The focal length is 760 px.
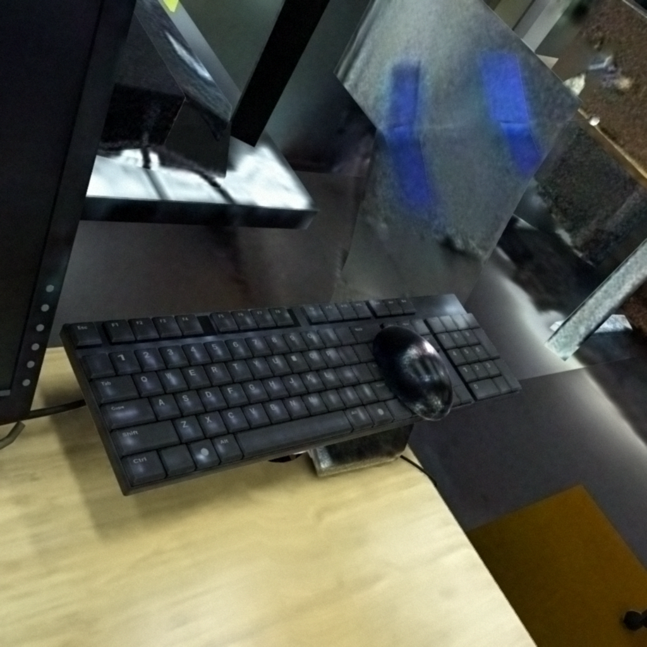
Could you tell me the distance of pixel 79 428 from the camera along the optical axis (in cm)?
54.5

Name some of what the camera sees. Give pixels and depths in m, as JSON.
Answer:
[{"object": "black keyboard", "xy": [309, 364], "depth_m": 0.605}, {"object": "computer mouse", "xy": [431, 379], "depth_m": 0.625}]

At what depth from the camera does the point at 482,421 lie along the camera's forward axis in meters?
2.14

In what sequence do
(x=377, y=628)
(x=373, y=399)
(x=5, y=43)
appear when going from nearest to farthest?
(x=5, y=43) → (x=377, y=628) → (x=373, y=399)

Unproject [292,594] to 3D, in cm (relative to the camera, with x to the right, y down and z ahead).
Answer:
(-2.2, 19.2, 54.0)

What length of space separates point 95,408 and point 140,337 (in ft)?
0.22

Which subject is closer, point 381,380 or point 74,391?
point 74,391

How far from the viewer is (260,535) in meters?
0.56

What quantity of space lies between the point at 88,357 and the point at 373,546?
272mm

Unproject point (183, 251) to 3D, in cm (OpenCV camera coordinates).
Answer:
(-36.4, -18.6, 198.2)

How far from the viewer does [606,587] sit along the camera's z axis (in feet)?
6.29

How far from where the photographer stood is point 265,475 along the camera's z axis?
0.60 meters

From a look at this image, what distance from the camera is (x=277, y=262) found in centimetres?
216.2

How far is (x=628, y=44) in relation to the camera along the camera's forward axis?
179.8cm

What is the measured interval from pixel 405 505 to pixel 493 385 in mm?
149

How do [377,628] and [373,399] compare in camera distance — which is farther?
[373,399]

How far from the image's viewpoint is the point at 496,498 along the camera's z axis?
1941mm

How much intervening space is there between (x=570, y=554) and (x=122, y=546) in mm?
1680
